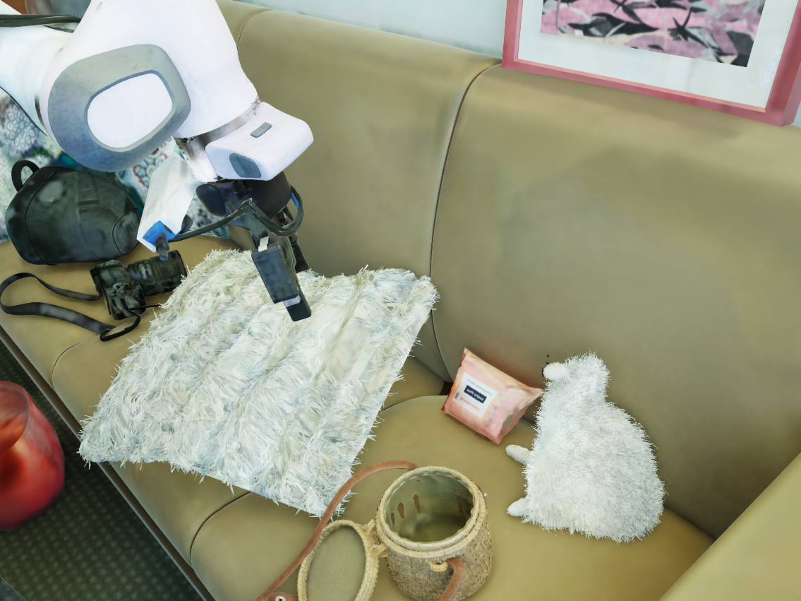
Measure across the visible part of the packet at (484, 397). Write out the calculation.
Real size ≈ 11.3 cm
Edges: (453, 381), (521, 417)
Size in pixels = √((521 − 453)² + (417 − 381)²) = 77 px
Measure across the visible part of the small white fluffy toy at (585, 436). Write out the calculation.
Real size ≈ 22.8 cm
Edges: (585, 355), (585, 533)
Size in pixels = 533 − 355 = 178 px
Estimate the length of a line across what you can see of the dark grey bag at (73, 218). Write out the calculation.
Real size ≈ 20.7 cm
Edges: (67, 263), (80, 171)
Size in pixels = √((80 − 67)² + (263 − 171)²) = 93 px
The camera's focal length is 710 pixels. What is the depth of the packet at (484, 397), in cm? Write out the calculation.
Depth = focal length × real size ÷ size in pixels = 710 × 11.3 ÷ 77 = 104.2 cm
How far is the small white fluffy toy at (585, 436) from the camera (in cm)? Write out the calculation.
Depth = focal length × real size ÷ size in pixels = 710 × 22.8 ÷ 178 = 90.9 cm
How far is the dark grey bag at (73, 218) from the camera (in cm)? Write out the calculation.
Depth = focal length × real size ÷ size in pixels = 710 × 20.7 ÷ 93 = 158.0 cm
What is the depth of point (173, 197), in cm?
65.5
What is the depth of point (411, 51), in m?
1.056
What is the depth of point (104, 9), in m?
0.547
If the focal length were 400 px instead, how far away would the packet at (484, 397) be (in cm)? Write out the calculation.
Depth = focal length × real size ÷ size in pixels = 400 × 11.3 ÷ 77 = 58.7 cm
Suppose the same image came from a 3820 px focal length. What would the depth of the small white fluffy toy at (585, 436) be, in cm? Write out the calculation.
Depth = focal length × real size ÷ size in pixels = 3820 × 22.8 ÷ 178 = 489.3 cm
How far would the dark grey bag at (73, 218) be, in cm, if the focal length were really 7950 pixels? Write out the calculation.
Depth = focal length × real size ÷ size in pixels = 7950 × 20.7 ÷ 93 = 1769.5 cm
